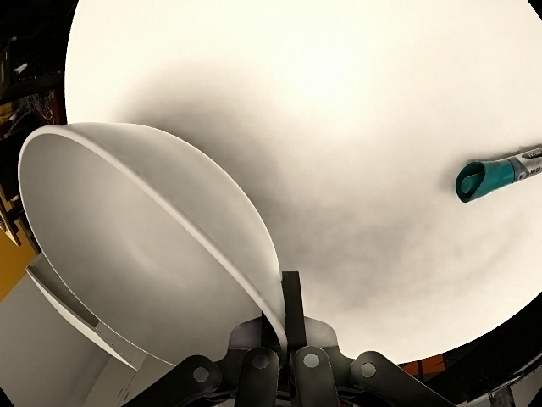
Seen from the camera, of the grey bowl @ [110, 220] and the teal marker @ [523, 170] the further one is the grey bowl.
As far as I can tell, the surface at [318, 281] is 16.9 cm from the camera.
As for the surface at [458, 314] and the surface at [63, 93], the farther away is the surface at [63, 93].
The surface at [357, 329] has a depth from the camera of 19.7 cm.
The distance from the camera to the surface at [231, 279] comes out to 14.9 cm.
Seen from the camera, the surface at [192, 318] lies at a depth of 15.6 cm.
